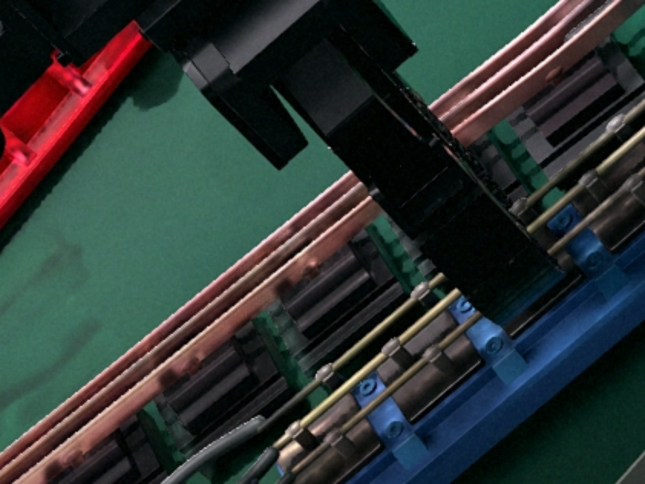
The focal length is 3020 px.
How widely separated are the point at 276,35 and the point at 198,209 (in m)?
0.306

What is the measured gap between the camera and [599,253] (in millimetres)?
966

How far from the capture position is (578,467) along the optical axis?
0.964 meters

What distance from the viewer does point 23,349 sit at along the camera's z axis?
1.158 meters

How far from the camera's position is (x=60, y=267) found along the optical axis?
1173 millimetres

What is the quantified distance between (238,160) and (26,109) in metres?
0.107

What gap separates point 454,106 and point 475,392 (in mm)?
122

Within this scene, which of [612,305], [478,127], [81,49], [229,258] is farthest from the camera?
[229,258]

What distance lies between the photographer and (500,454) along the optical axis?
0.987m

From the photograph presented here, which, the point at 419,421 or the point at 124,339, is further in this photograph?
the point at 124,339

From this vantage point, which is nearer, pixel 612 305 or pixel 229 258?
pixel 612 305

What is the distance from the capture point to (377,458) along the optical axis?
97.4 cm

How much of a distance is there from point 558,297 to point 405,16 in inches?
8.10

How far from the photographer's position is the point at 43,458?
1.064 metres

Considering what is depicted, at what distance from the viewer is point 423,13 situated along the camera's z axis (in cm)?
113.2

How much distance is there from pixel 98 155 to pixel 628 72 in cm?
25.6

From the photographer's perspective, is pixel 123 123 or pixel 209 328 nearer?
pixel 209 328

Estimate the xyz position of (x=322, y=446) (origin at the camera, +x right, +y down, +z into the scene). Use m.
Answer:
(0.000, 0.066, 0.973)

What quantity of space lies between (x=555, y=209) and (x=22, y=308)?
0.917 ft

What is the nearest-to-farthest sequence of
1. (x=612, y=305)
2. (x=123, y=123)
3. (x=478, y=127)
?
(x=612, y=305) → (x=478, y=127) → (x=123, y=123)

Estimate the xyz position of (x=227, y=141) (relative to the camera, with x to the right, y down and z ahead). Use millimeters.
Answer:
(-36, -38, 1157)

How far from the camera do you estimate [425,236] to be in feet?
2.960

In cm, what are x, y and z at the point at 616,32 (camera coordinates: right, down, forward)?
(10.4, -7.4, 106.6)
